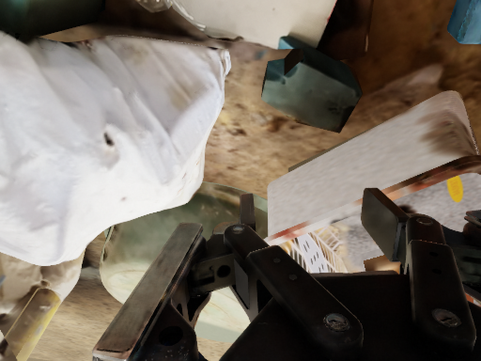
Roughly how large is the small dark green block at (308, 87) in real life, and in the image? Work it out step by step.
Real size ≈ 14.2 cm
Edges: (266, 67), (354, 109)
Size in pixels = √((354 - 266)² + (109 - 67)²) = 98 px
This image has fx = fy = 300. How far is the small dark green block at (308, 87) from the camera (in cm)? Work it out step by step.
Distance from the camera = focal length · real size / size in pixels = 300 · 14.2 / 98 = 43.5 cm
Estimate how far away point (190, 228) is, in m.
0.115
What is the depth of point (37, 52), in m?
0.330
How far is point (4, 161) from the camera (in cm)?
32.9
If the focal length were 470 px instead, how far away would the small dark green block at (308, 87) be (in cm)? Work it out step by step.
Distance from the camera = focal length · real size / size in pixels = 470 · 14.2 / 98 = 68.1 cm
